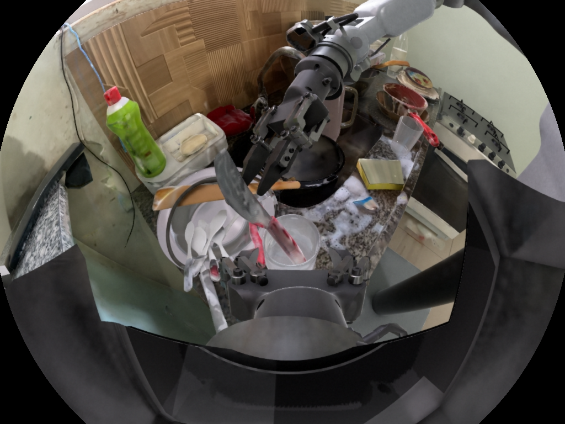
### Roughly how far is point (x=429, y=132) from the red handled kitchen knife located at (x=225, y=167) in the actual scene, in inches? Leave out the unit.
21.5

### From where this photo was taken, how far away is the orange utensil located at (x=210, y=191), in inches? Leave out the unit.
13.9

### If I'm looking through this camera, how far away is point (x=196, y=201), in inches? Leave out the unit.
13.5

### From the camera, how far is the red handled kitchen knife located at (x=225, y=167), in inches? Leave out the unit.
7.2

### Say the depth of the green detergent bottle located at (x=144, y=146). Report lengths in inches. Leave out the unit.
12.0

